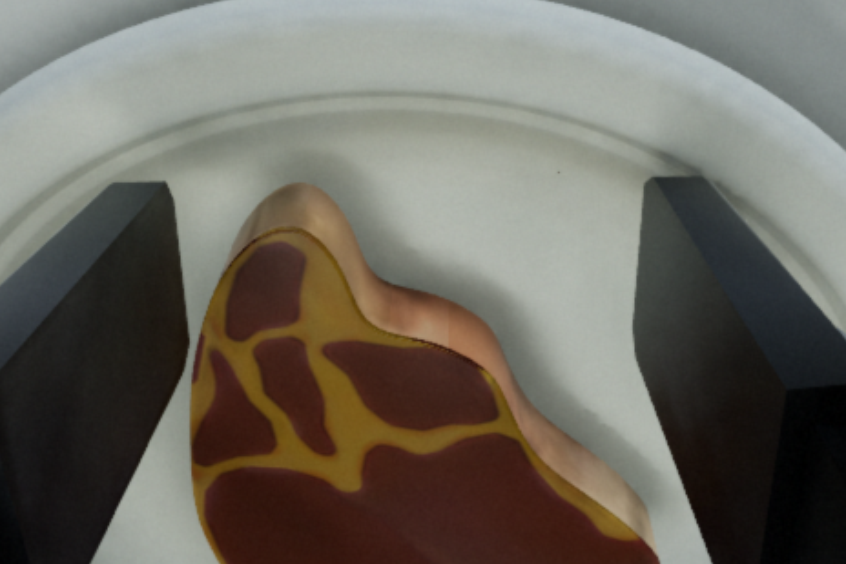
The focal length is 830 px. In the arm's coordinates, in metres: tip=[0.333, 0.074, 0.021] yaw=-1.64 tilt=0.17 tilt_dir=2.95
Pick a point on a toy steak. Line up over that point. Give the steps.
Toy steak: at (440, 517)
Where the gripper would land: (419, 185)
Error right in the picture ≈ 0.002 m
Error up in the picture ≈ -0.049 m
Picture right, in the arm's axes = (cos(yaw), sin(yaw)) = (cos(-1.64), sin(-1.64)) = (-0.069, -0.998)
Picture up, in the arm's axes = (-sin(yaw), cos(yaw)) = (0.998, -0.069)
Move = error right * picture right + error up * picture up = 0.002 * (-0.069, -0.998) + (-0.049) * (0.998, -0.069) = (-0.049, 0.001) m
Goal = tip + move = (0.333, 0.074) + (-0.049, 0.001) = (0.284, 0.075) m
Length of the move = sqrt((-0.049)^2 + 0.001^2) = 0.049 m
Lined up before the move (within 0.02 m)? 0.049 >= 0.02, so no
